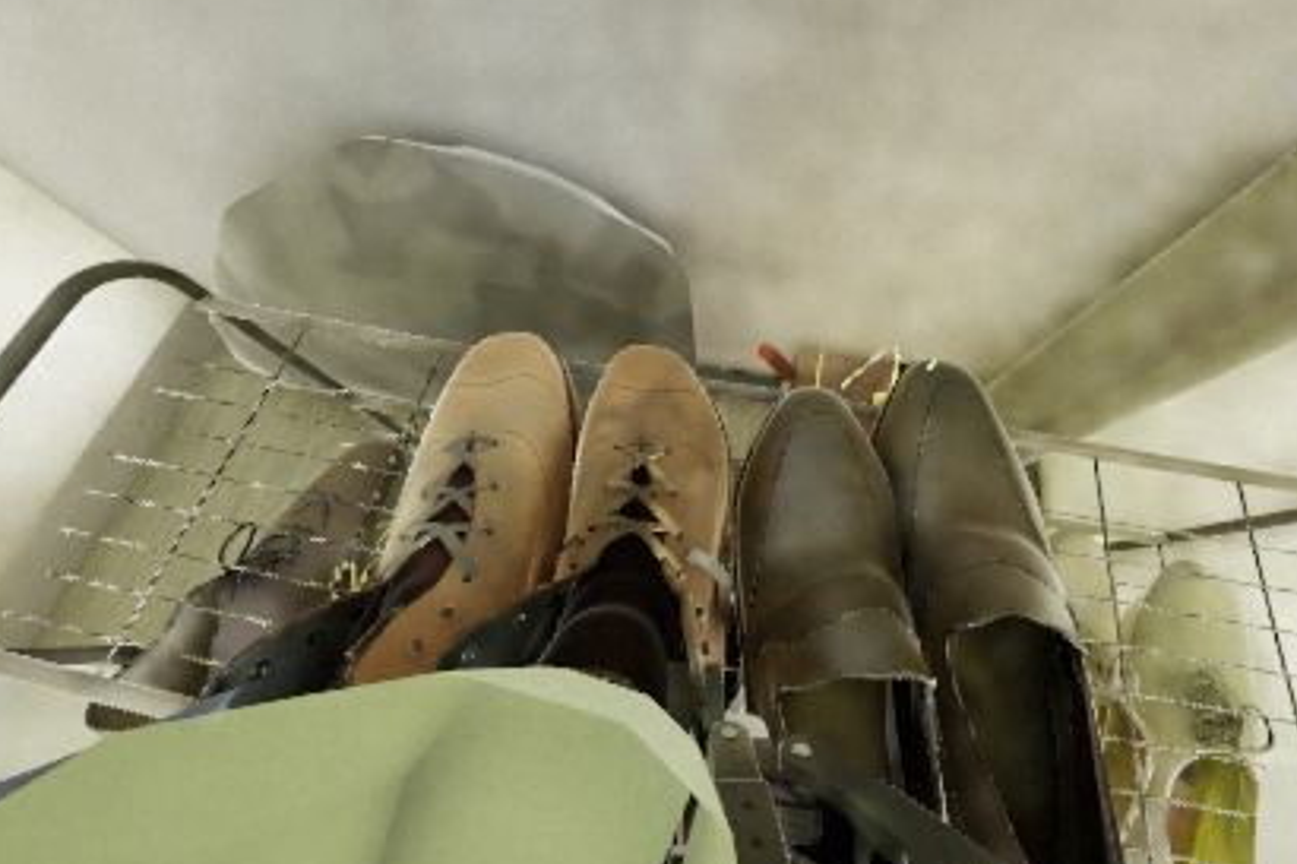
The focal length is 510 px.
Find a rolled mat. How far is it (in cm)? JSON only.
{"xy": [1143, 346], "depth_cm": 49.7}
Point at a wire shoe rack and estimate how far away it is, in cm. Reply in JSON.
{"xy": [71, 295], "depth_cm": 34.5}
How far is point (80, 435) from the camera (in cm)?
80.4
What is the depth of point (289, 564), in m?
0.465
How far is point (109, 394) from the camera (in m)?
0.832
